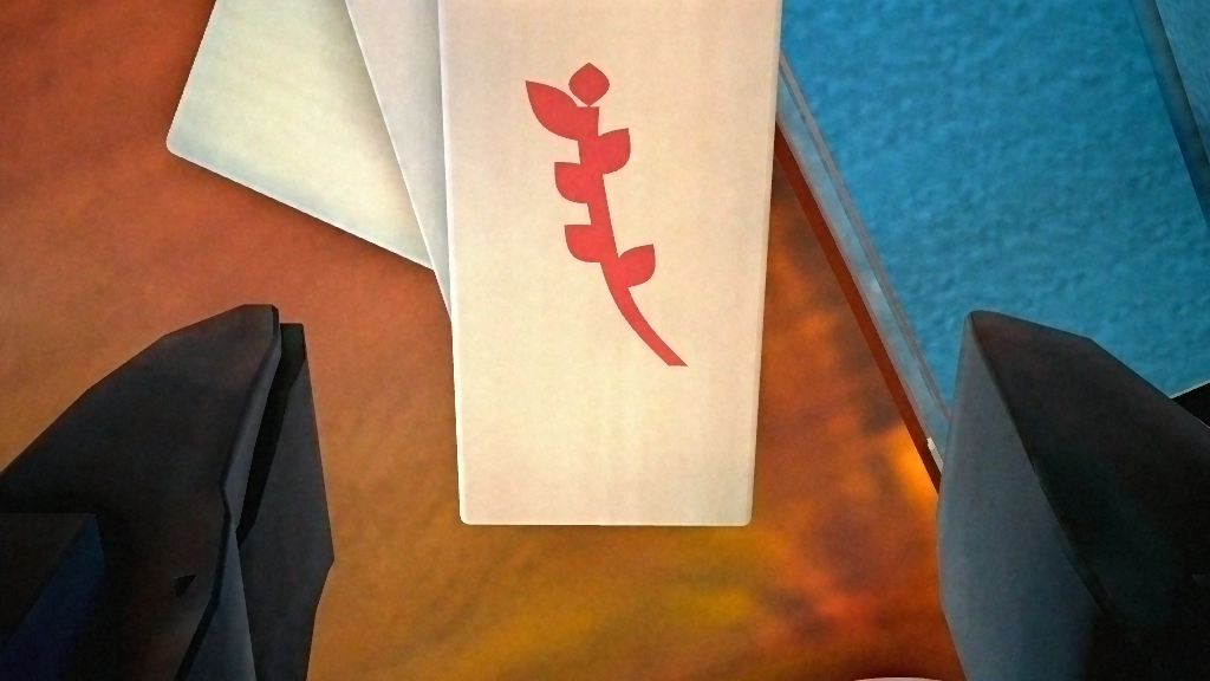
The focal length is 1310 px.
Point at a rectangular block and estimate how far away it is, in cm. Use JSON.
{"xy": [605, 105], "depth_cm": 11.5}
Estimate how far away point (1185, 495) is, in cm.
8.3
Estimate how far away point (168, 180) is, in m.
0.16
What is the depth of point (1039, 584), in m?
0.08
